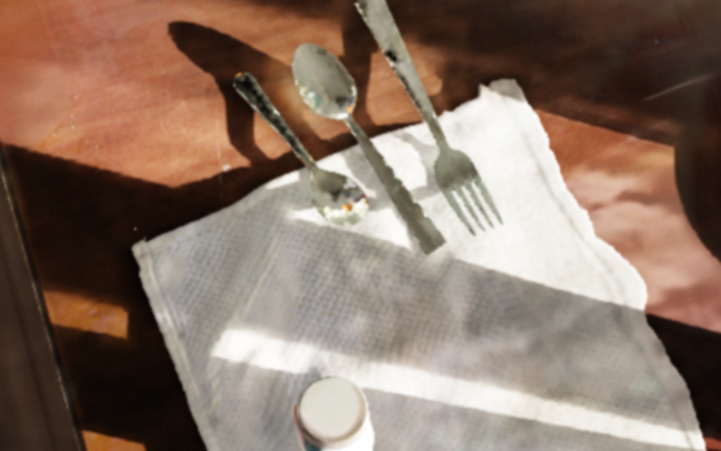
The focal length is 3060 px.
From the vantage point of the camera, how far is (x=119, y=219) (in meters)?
1.946

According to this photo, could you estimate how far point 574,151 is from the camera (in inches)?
77.25

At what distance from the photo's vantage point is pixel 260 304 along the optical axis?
1.913 metres

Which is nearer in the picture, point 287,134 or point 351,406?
point 351,406

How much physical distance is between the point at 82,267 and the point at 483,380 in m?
0.264

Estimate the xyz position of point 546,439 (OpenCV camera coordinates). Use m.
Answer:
(0.115, 0.132, 1.891)

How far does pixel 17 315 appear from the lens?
2718mm

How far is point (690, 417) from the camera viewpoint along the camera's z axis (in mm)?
1898

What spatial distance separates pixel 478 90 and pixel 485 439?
23.3cm

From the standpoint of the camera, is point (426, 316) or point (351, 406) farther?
point (426, 316)

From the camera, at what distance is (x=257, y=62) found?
198.3cm

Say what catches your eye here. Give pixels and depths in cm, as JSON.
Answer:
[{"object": "fork", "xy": [452, 177], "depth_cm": 195.2}, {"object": "white cloth", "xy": [562, 360], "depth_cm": 191.1}, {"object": "small spoon", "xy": [336, 203], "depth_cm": 194.5}]

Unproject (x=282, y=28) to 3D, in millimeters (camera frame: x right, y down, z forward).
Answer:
(-51, -128, 1992)

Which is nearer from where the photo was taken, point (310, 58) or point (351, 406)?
point (351, 406)

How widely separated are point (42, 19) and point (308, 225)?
0.227 m

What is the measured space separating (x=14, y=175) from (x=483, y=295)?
1.016 feet

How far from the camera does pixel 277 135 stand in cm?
196.6

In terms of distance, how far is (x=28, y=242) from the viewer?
194.1 centimetres
